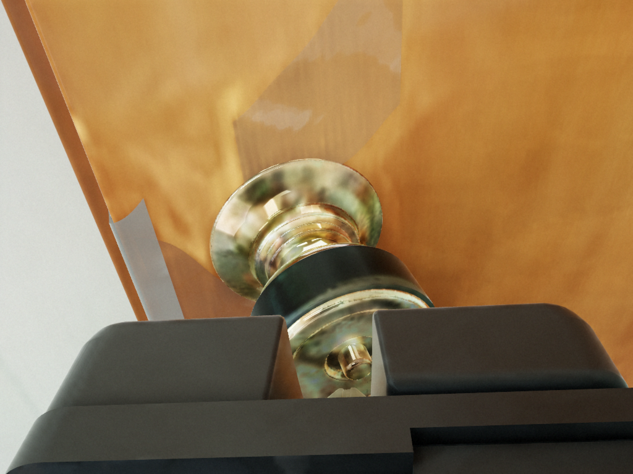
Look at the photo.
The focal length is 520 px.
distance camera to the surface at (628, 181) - 9.3 in
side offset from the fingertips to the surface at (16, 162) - Left 7.5 in
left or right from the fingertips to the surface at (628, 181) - Right
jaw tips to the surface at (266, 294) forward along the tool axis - 0.4 in
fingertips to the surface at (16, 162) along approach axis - 6.8 in
